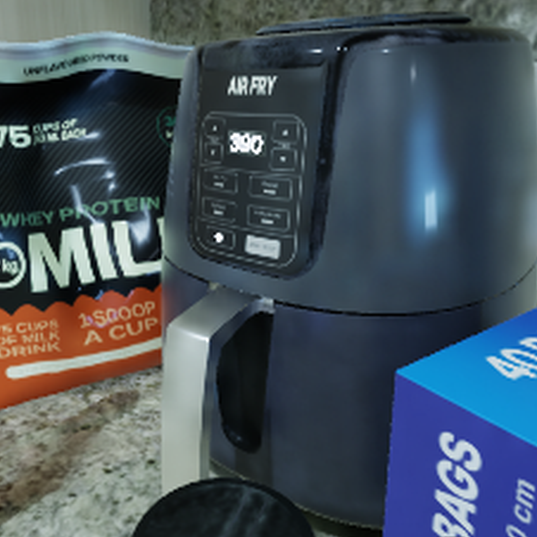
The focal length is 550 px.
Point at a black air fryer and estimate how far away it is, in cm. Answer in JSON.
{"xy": [376, 191], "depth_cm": 28.9}
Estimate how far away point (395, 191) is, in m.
0.29
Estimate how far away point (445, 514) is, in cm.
19.7
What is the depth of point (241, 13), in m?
0.63
